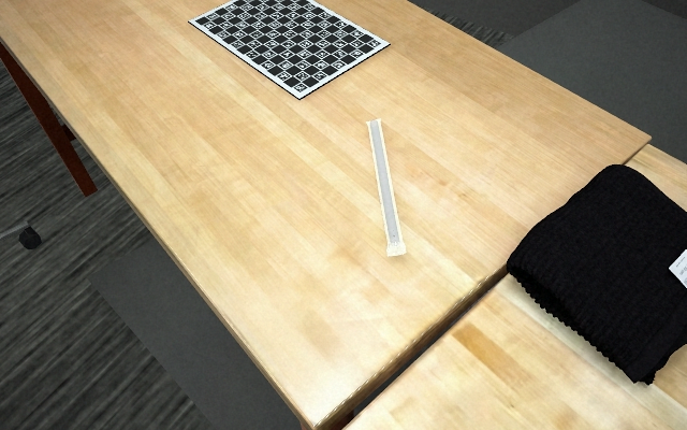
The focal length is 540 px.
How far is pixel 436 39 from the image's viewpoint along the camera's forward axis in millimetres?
897

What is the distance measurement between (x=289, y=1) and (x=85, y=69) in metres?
0.37

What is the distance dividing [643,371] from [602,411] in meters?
0.05

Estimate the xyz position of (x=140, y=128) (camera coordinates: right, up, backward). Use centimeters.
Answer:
(-29.4, 12.5, -77.3)

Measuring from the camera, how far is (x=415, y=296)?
593 mm

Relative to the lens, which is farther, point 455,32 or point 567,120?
point 455,32

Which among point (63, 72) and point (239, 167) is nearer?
point (239, 167)

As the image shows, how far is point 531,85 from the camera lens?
816mm

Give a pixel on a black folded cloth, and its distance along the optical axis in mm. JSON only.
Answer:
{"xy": [624, 307], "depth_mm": 540}

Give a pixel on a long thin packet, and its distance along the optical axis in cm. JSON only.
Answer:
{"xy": [383, 178], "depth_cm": 68.6}

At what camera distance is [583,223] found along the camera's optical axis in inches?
23.38

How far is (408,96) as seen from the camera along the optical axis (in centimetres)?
80.6

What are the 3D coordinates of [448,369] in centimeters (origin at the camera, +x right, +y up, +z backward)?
(10.6, -15.6, -54.1)

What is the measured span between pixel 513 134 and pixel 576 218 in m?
0.19

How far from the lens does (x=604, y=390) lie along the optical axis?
0.52 metres

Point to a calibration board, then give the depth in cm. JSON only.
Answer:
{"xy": [300, 56], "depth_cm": 86.8}

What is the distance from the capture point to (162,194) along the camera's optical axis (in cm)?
69.4

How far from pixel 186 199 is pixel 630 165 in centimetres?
58.6

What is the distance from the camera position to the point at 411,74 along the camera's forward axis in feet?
2.75

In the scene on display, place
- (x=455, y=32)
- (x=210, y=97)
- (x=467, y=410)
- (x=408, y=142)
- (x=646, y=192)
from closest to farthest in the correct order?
(x=467, y=410)
(x=646, y=192)
(x=408, y=142)
(x=210, y=97)
(x=455, y=32)
